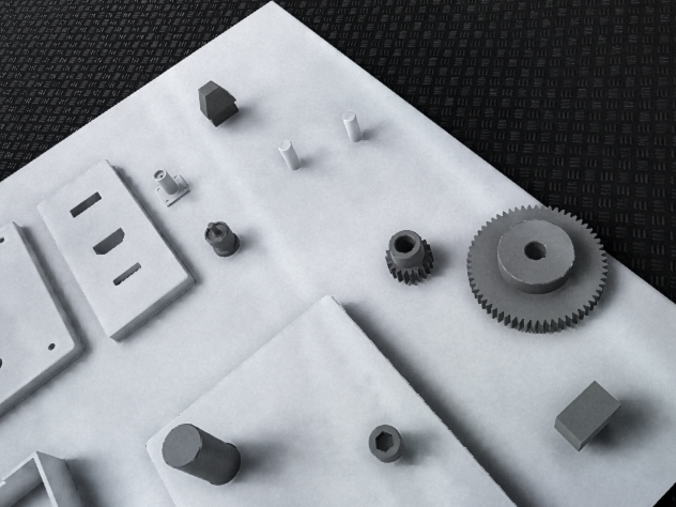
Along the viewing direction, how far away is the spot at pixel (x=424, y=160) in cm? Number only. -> 33
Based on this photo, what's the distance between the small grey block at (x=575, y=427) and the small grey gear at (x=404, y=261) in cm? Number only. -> 10
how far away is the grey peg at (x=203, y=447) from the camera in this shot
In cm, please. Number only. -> 23
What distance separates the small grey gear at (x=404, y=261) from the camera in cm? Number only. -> 28
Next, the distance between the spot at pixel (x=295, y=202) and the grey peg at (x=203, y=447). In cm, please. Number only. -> 15
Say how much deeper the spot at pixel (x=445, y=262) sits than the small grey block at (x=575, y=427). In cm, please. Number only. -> 8
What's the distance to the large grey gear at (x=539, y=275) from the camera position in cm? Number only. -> 26
